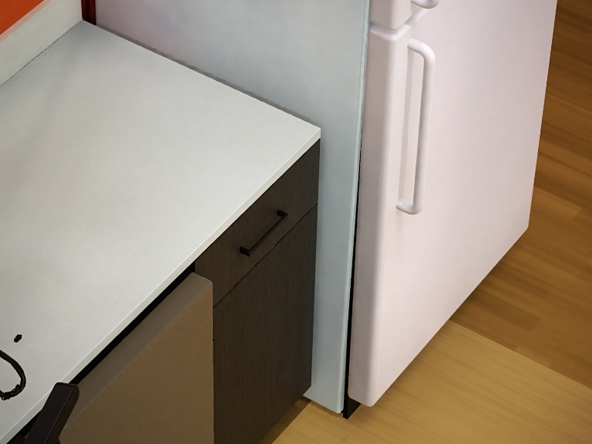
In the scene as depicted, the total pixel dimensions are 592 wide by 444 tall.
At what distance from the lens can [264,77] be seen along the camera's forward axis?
4.398 metres

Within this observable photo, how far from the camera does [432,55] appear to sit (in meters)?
4.176

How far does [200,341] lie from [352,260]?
555 millimetres

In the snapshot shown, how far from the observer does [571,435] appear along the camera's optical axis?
16.091 ft

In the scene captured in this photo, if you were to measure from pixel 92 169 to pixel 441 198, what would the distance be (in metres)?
0.835

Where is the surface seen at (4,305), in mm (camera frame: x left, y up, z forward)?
(531, -152, 3964)

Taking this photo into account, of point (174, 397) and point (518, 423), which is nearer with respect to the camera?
point (174, 397)

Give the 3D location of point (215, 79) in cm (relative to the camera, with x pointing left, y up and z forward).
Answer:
(16.6, 29.5, 448.9)

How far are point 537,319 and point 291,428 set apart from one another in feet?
2.240

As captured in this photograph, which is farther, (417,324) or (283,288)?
(417,324)

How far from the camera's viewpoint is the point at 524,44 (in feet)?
15.531

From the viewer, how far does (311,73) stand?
431.1 cm

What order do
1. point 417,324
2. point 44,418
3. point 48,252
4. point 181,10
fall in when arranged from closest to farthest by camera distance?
point 44,418, point 48,252, point 181,10, point 417,324

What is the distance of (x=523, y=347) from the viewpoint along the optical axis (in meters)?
5.103

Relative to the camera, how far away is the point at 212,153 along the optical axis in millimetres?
4282

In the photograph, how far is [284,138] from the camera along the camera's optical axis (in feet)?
14.168

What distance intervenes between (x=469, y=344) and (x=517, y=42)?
0.792 metres

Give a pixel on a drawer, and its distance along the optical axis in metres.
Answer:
(259, 220), 4.271 metres
